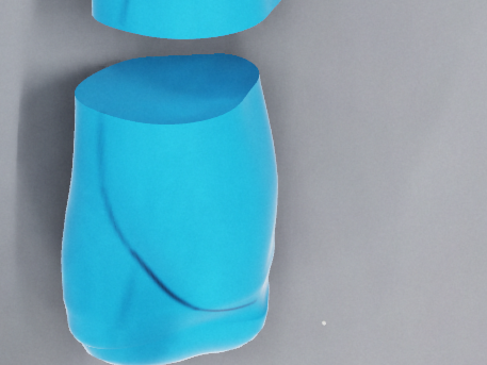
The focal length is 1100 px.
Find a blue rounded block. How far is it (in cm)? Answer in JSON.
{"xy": [134, 220], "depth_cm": 15.5}
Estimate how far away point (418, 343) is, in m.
0.196
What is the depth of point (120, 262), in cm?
16.2
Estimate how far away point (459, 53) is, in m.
0.168
